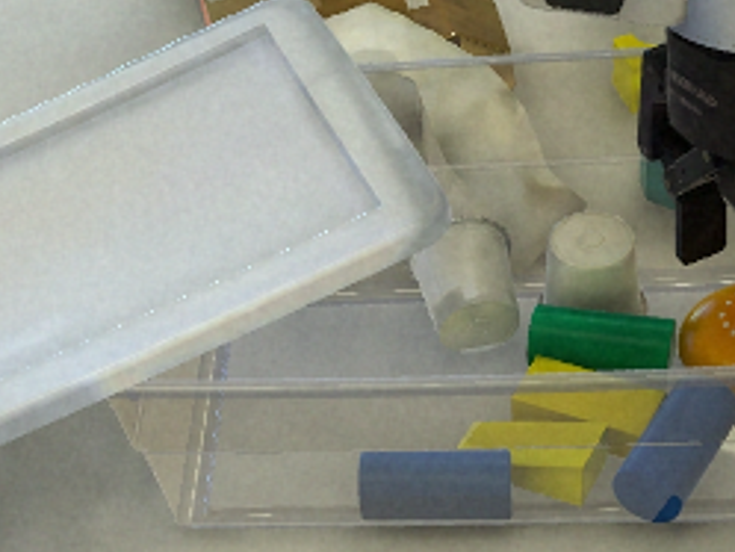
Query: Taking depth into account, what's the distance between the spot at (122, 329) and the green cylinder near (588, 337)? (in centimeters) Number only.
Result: 22.1
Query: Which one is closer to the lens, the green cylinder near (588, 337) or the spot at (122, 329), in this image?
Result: spot at (122, 329)
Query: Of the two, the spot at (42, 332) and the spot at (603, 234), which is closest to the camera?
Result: spot at (42, 332)
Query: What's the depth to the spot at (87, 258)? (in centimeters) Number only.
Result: 74.5
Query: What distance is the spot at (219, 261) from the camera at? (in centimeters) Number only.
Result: 71.9
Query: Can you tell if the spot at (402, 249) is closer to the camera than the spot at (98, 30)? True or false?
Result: True.
